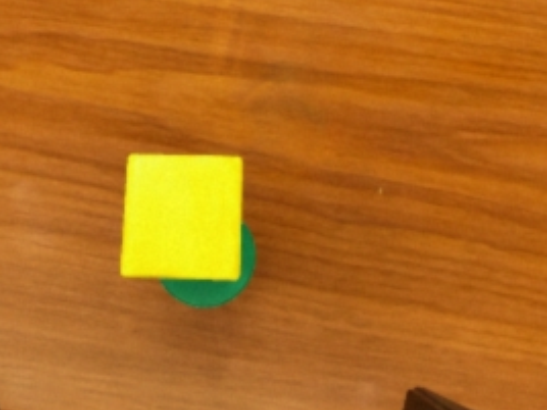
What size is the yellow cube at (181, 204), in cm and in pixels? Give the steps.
Real size ≈ 3.0 cm
Endpoints: (180, 279), (183, 155)
Size in pixels = √((183 - 180)² + (279 - 155)²) = 124 px
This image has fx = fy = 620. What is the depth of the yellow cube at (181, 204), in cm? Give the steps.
Depth = focal length × real size / size in pixels = 620 × 3.0 / 124 = 15.0 cm
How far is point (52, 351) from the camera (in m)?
0.229
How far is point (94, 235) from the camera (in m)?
0.239
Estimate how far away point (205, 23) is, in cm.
25.9
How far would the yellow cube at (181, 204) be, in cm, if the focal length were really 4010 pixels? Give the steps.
Depth = focal length × real size / size in pixels = 4010 × 3.0 / 124 = 97.0 cm
